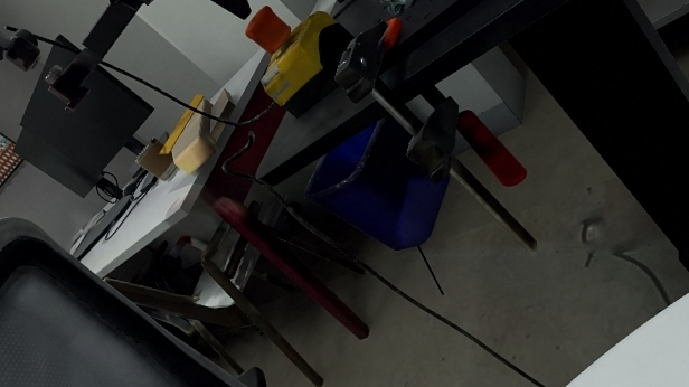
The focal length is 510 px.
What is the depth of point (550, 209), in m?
1.326
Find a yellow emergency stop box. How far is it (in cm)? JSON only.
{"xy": [285, 78], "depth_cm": 53.2}
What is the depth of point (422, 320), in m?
1.456
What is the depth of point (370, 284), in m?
1.753
